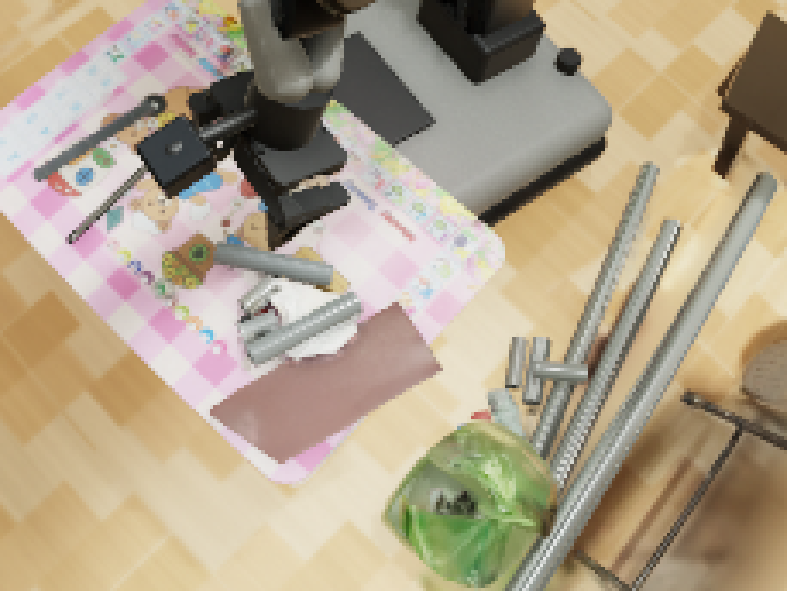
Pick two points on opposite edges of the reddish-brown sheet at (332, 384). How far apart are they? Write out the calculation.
Real span ≈ 24.0 cm
Edges: (240, 438), (421, 333)
Span in the image = sqrt((421 - 240)^2 + (438 - 333)^2) = 209 px
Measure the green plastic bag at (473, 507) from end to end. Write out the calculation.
Real span ≈ 21.2 cm
Edges: (422, 559), (532, 450)
Span in the image = sqrt((532 - 422)^2 + (559 - 450)^2) = 155 px
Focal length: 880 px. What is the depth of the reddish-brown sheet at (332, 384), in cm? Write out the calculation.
Depth = focal length * real span / span in the image = 880 * 24.0 / 209 = 101.1 cm
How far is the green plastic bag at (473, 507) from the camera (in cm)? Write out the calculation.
Depth = focal length * real span / span in the image = 880 * 21.2 / 155 = 120.4 cm
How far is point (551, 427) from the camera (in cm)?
130.1
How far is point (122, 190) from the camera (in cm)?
101.0
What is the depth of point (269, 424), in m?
0.94
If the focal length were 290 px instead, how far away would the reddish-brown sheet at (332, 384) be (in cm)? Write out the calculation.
Depth = focal length * real span / span in the image = 290 * 24.0 / 209 = 33.3 cm
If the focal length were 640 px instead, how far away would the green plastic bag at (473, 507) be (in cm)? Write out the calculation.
Depth = focal length * real span / span in the image = 640 * 21.2 / 155 = 87.5 cm
